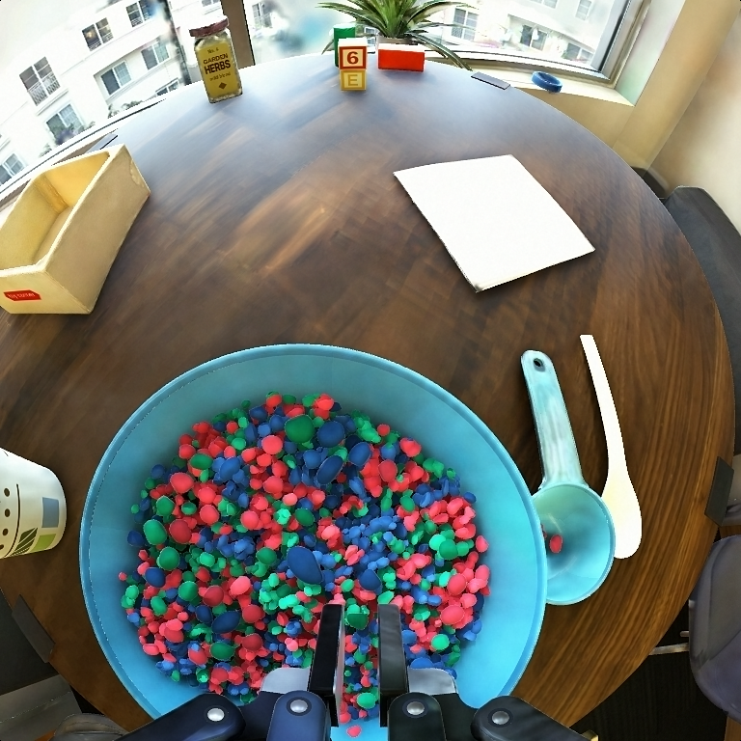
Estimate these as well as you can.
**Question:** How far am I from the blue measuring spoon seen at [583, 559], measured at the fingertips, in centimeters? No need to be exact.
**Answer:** 13 centimeters

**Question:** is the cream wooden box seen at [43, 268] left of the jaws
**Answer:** Yes

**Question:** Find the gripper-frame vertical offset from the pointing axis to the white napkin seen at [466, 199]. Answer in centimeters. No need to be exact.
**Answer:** Up: 20 centimeters

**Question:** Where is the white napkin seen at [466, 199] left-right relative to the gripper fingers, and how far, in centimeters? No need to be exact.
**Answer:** Right: 8 centimeters

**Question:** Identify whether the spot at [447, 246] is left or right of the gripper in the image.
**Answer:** Right

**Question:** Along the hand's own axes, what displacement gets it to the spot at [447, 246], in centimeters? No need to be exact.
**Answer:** Right: 6 centimeters, up: 16 centimeters, forward: 15 centimeters

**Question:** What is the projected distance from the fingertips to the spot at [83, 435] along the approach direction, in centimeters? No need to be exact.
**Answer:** 9 centimeters

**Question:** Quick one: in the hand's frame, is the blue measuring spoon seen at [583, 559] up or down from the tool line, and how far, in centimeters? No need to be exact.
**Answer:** Down: 2 centimeters

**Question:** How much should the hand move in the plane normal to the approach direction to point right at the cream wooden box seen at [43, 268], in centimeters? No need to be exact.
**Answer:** Left: 21 centimeters, up: 14 centimeters

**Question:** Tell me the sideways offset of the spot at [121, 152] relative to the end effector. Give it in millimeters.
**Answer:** Left: 198 millimeters

